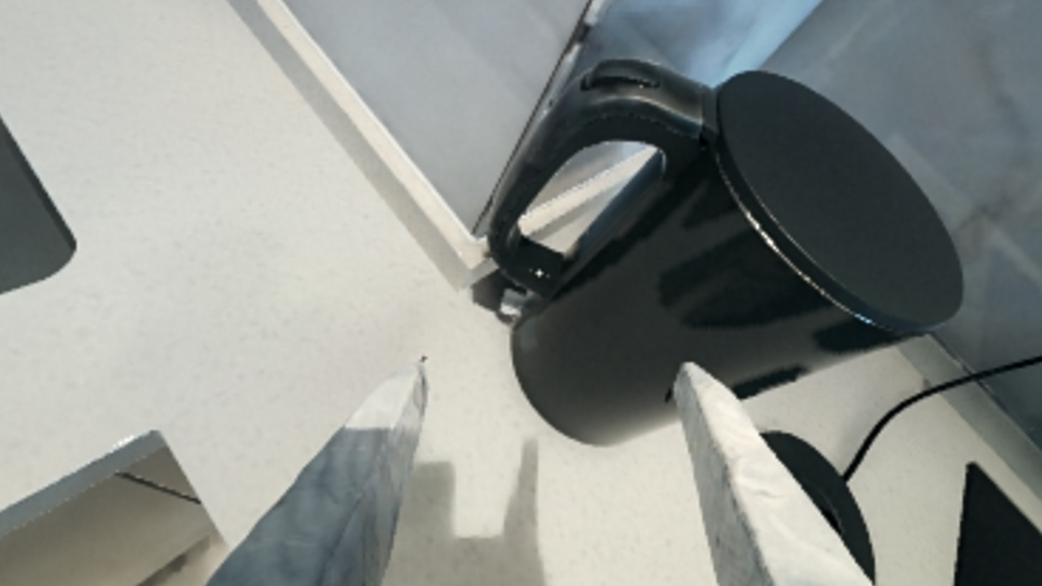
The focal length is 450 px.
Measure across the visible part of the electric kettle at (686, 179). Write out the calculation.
Actual size ≈ 15.0 cm
Edges: (643, 59), (764, 391)
Apparent size = √((764 - 643)² + (391 - 59)²) = 353 px
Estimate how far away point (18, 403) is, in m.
0.21
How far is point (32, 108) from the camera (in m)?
0.28
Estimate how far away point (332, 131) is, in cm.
35.6
